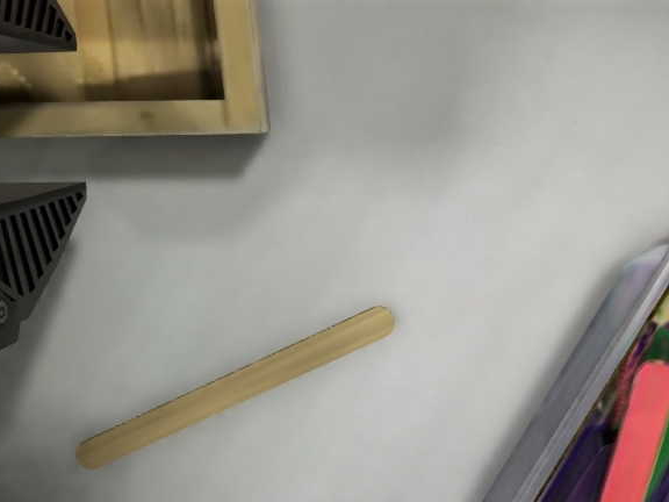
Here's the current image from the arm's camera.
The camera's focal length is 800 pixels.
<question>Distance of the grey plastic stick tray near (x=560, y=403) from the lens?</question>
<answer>22.5 cm</answer>
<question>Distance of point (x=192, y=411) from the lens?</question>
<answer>24.6 cm</answer>
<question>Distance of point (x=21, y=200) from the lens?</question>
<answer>16.5 cm</answer>
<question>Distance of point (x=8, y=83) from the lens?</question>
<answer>23.0 cm</answer>
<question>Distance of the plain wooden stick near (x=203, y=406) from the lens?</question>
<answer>24.5 cm</answer>
